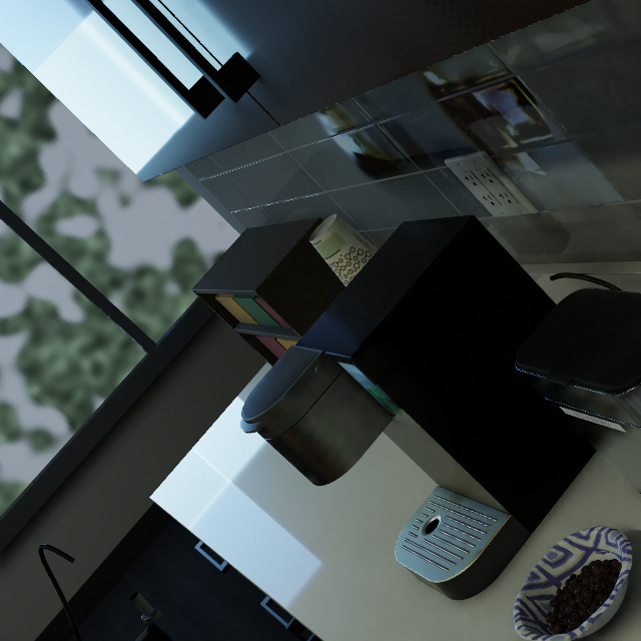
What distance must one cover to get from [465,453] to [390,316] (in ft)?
0.622

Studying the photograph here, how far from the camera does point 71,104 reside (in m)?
1.375

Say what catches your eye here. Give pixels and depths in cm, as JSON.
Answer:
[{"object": "drip grill plate", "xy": [453, 545], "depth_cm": 140.3}, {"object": "drip tray", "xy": [478, 576], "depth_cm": 135.5}, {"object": "coffee machine", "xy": [460, 394], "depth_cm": 133.1}]

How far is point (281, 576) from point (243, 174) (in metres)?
0.899

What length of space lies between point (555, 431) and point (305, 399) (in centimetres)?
30.7

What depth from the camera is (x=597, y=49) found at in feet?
3.757

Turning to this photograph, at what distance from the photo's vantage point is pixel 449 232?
1.342m

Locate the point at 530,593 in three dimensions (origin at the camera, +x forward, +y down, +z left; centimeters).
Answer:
(124.2, 30.0, -23.0)

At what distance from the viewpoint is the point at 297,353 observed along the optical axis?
4.647 ft

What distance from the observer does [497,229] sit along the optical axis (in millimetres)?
1676

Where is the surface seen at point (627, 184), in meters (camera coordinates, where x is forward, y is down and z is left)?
(1.316, -0.158, -0.357)

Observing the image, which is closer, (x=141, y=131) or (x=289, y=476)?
(x=141, y=131)

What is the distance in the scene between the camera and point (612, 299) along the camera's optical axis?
3.825ft

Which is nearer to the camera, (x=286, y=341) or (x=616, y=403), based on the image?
(x=616, y=403)

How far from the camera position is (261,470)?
86.79 inches

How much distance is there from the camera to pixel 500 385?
134.9cm

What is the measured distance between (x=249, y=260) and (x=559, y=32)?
3.955ft

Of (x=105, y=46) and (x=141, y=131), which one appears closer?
(x=105, y=46)
